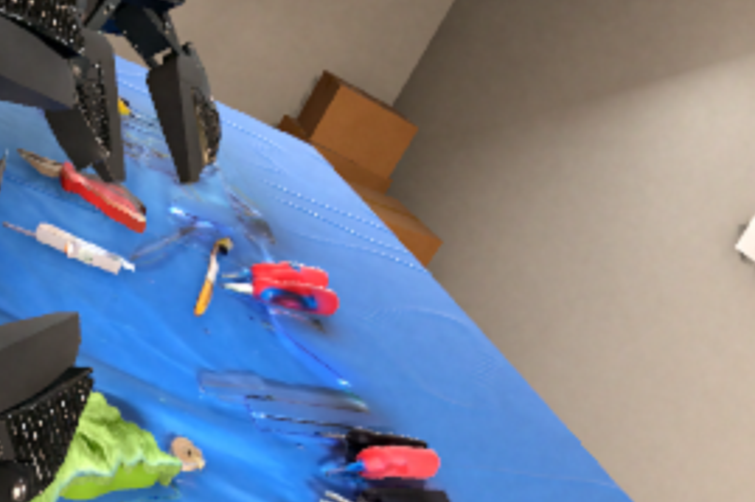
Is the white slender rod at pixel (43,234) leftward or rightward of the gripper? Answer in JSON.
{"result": "left"}

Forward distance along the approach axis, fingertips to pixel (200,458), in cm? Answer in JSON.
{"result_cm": 22.1}

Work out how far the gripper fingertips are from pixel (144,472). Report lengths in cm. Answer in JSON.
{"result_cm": 23.5}

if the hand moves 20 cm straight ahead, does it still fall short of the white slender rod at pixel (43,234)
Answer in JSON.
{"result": true}

